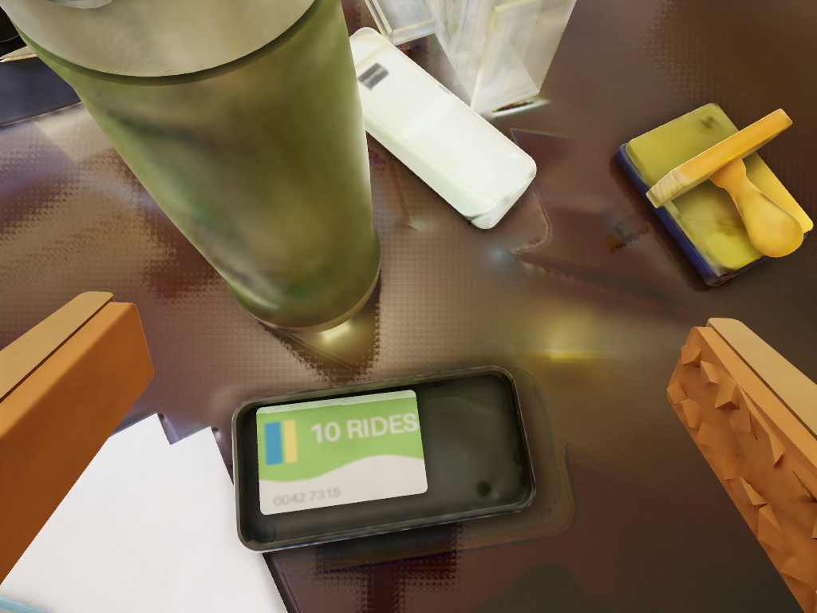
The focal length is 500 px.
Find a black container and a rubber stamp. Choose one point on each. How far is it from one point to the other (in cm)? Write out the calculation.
Black container: at (470, 418), depth ≈ 26.9 cm
Rubber stamp: at (788, 235), depth ≈ 26.7 cm
Gap in the image plane ≈ 19.5 cm
Depth gap = 26.9 − 26.7 = 0.2 cm
Distance = √(gap in the image plane² + depth gap²) = √(19.5² + 0.2²) = 19.5 cm
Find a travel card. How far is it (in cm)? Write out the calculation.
Location: (314, 456)
Opposite edges: (258, 461), (422, 441)
Apparent span = √((422 − 258)² + (461 − 441)²) = 165 px
Actual span ≈ 8.3 cm
Depth = focal length × actual span ÷ apparent span = 500 × 8.3 ÷ 165 = 25.2 cm
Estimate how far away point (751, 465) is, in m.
0.053
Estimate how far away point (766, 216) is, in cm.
27.2
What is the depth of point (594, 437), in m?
0.271
